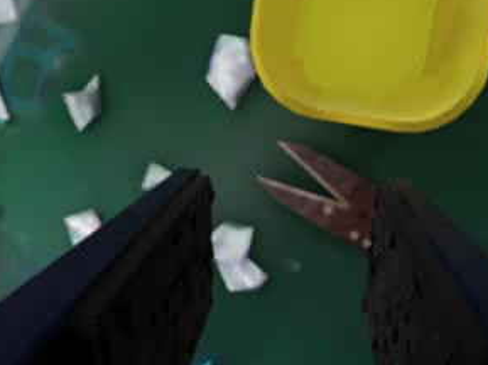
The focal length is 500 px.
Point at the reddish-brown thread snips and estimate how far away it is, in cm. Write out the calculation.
Location: (352, 207)
Edges: (309, 219), (340, 165)
Apparent span = sqrt((340 - 309)^2 + (219 - 165)^2) = 62 px
Real span: about 2.1 cm
Distance = focal length * real span / apparent span = 500 * 2.1 / 62 = 16.9 cm
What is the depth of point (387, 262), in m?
0.071
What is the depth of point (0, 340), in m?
0.034
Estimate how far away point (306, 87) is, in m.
0.160
